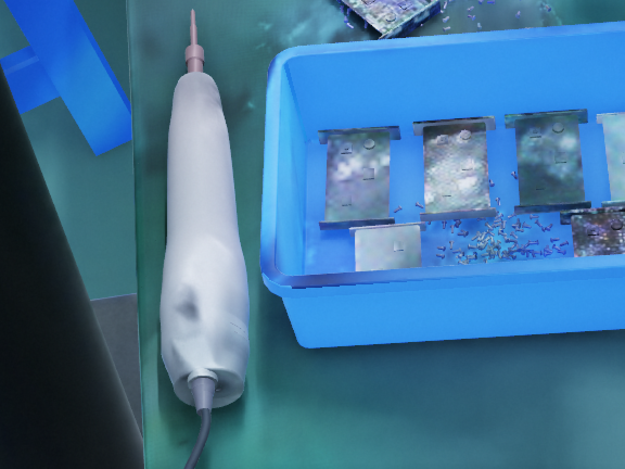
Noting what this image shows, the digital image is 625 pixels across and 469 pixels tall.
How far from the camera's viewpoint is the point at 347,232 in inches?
40.50

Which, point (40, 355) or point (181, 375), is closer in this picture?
point (181, 375)

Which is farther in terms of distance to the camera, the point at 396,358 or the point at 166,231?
the point at 166,231

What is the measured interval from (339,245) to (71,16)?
99.3 centimetres

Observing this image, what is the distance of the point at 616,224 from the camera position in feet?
3.267

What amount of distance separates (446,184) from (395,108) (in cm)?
5.4

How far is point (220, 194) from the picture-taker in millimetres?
1018

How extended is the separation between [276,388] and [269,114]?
0.463 ft

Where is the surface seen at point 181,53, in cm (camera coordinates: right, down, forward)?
(-7.6, -10.5, 112.9)

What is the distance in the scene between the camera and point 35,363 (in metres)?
1.212

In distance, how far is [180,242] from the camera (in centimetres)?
99.3

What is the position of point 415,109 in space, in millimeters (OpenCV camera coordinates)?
(56, -68, 1050)

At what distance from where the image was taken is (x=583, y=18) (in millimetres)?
1105

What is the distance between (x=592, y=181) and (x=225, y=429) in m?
0.238

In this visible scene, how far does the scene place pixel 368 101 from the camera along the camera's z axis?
1.047m

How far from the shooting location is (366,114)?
1.054 meters

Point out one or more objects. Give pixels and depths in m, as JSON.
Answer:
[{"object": "rectangular metal plate", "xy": [355, 187], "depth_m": 1.036}, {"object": "dark grey power cord", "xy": [192, 464], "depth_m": 0.917}, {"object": "off-white power screwdriver", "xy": [200, 155], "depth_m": 1.033}]

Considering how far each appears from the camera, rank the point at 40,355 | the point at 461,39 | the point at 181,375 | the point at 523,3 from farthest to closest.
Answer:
the point at 40,355, the point at 523,3, the point at 461,39, the point at 181,375
